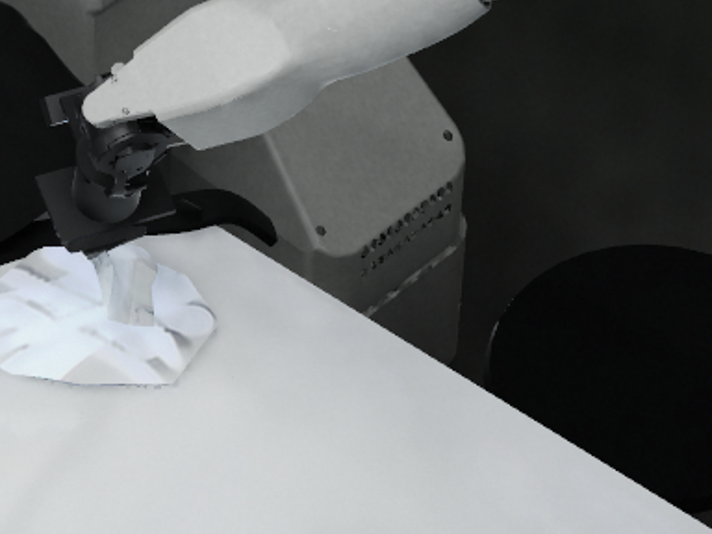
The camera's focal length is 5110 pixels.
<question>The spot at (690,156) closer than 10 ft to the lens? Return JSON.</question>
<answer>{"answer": false}</answer>
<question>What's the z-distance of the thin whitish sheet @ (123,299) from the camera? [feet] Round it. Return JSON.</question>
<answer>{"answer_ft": 14}</answer>
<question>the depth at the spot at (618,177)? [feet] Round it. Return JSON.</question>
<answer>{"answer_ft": 18}</answer>
